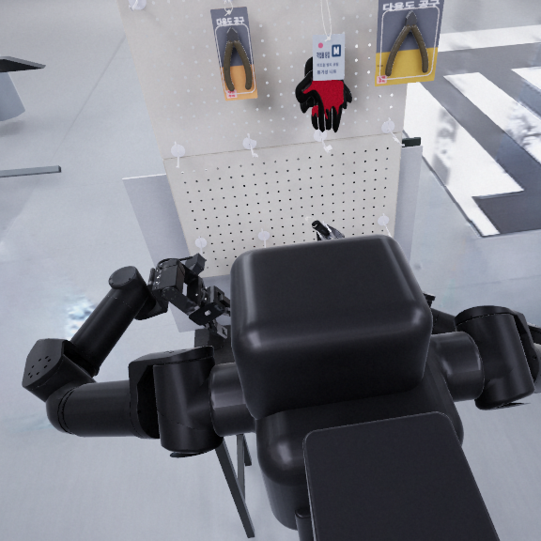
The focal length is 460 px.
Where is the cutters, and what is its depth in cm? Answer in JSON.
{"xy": [236, 80], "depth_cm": 94.5}
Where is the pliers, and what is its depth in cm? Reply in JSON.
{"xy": [397, 31], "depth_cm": 92.6}
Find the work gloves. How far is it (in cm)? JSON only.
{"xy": [332, 91], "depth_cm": 97.1}
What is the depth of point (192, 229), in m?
1.267
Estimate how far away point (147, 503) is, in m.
1.990
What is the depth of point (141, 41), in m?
0.943
